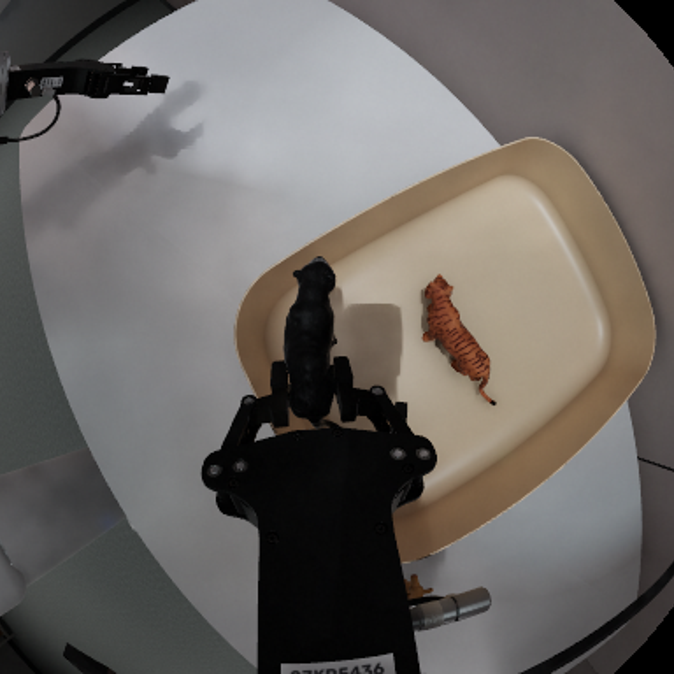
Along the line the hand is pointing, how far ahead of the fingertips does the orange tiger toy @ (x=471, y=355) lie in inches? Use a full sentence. Moving straight along its axis, the tool tip reaches the level of the orange tiger toy @ (x=471, y=355) after 1.4 in.
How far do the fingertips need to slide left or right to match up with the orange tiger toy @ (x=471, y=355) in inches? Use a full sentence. The TCP must translate sideways to align with the orange tiger toy @ (x=471, y=355), by 4.9 in to the right.
